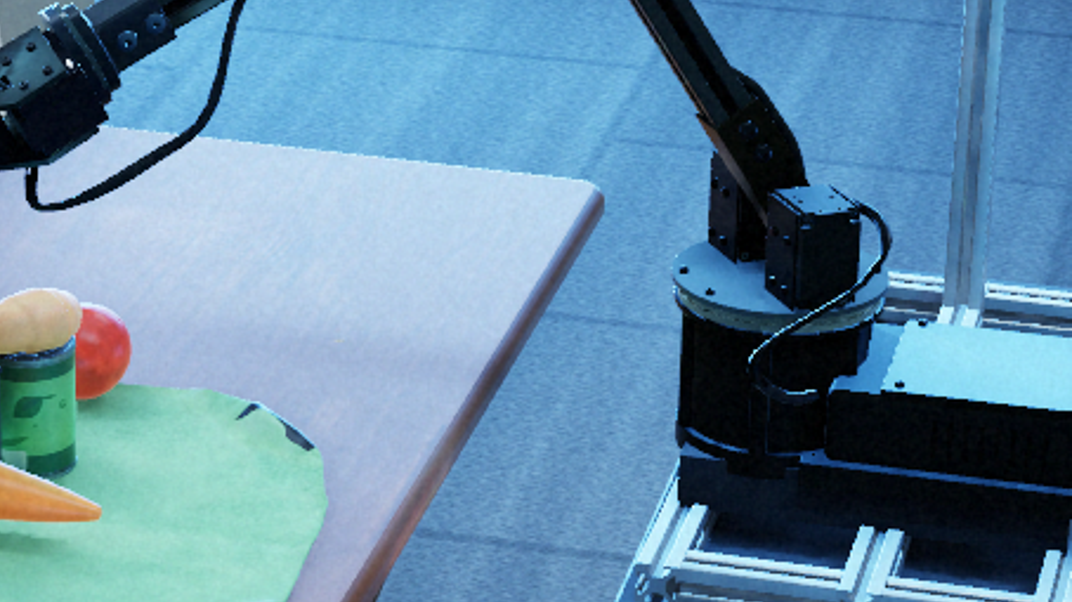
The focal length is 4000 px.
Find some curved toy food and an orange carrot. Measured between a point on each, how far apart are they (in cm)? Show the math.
Curved toy food: at (55, 326), depth ~ 178.8 cm
Orange carrot: at (24, 489), depth ~ 173.0 cm
Difference across the image ~ 6.9 cm
Depth difference = 178.8 - 173.0 = 5.8 cm
Distance = sqrt(difference across the image**2 + depth difference**2) = sqrt(6.9**2 + 5.8**2) = 9.0 cm
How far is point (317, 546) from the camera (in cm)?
176.1
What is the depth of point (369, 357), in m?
1.96
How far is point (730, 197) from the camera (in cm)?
183.2
